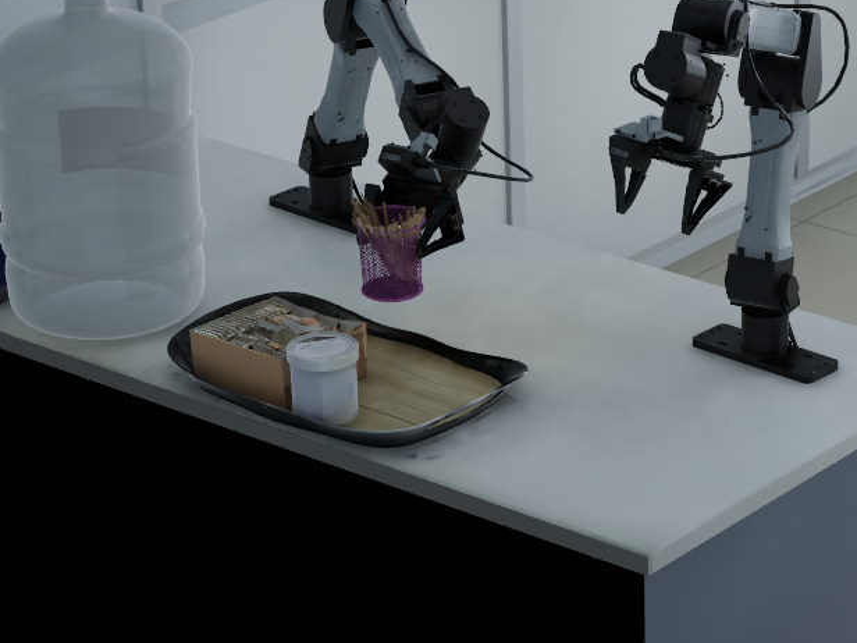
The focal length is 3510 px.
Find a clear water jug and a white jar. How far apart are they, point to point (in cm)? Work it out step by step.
Clear water jug: at (105, 259), depth: about 456.8 cm
White jar: at (338, 402), depth: about 436.9 cm
Offset across the image: about 37.4 cm
Depth offset = 456.8 - 436.9 = 19.9 cm
Total distance = sqrt(offset across the image^2 + depth offset^2) = sqrt(37.4^2 + 19.9^2) = 42.4 cm
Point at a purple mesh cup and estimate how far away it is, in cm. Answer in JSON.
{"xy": [370, 290], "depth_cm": 450.8}
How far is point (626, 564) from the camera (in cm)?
409.3
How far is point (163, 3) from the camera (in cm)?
584.8
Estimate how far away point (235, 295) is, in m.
4.785
